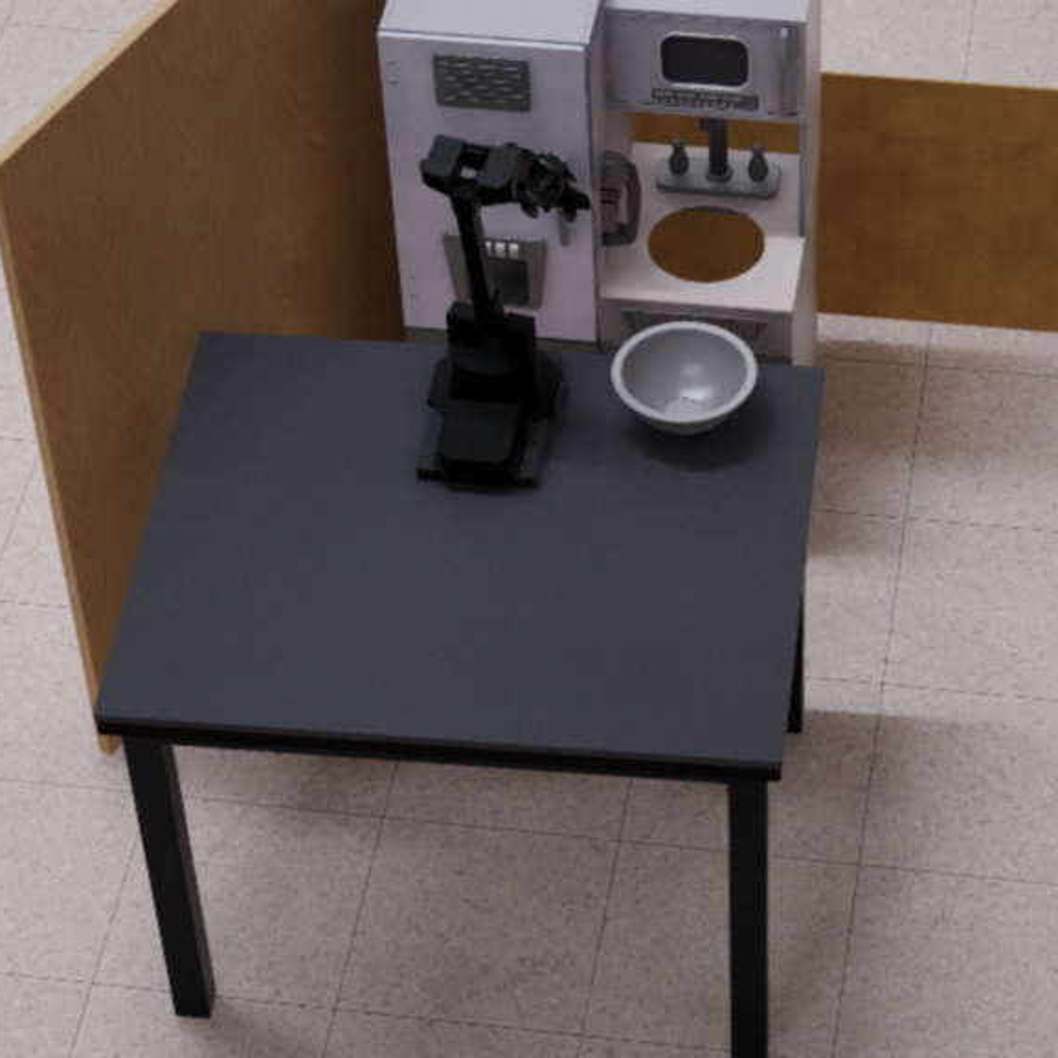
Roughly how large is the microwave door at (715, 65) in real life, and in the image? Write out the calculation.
Actual size ≈ 23.9 cm
Edges: (608, 58), (799, 72)
Apparent size = √((799 − 608)² + (72 − 58)²) = 192 px
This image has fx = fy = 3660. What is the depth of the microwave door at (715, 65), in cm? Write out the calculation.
Depth = focal length × actual size / apparent size = 3660 × 23.9 / 192 = 455.6 cm
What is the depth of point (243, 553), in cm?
417.9
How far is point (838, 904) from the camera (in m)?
4.551
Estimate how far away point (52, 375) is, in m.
4.288
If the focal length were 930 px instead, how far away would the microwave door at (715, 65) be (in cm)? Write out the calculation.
Depth = focal length × actual size / apparent size = 930 × 23.9 / 192 = 115.8 cm
